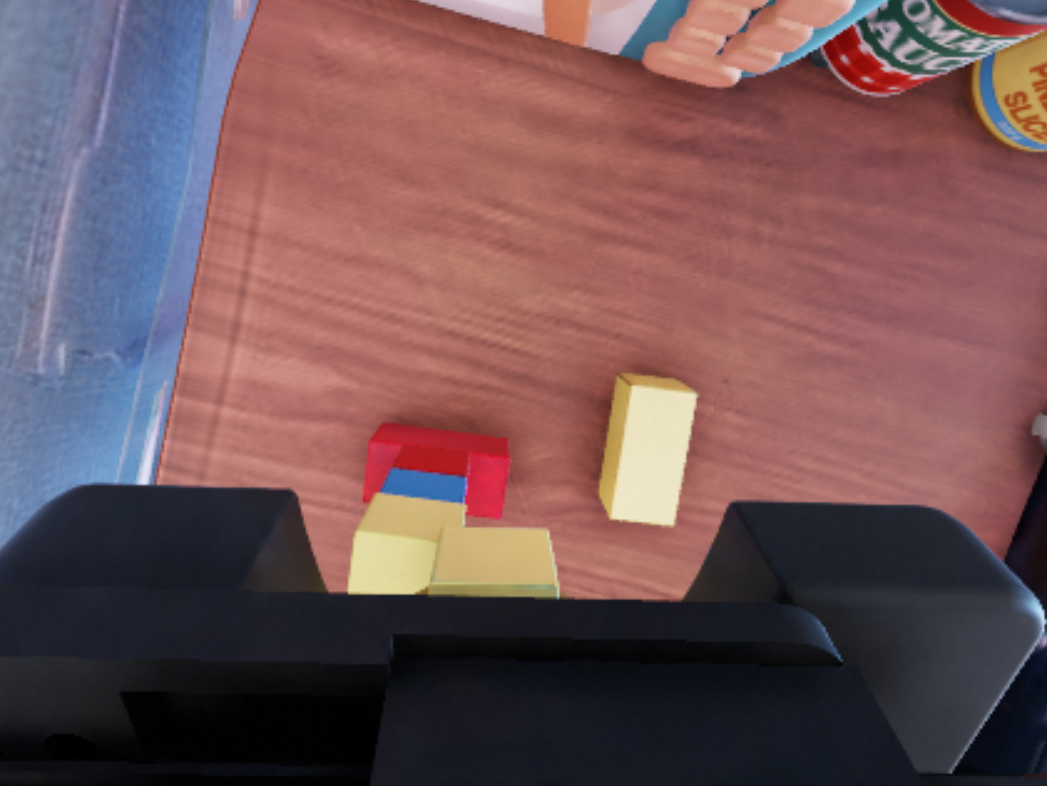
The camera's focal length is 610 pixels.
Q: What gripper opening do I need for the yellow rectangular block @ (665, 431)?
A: 35 mm.
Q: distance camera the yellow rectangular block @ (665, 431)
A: 261 mm.
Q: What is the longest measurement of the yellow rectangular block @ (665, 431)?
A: 64 mm.
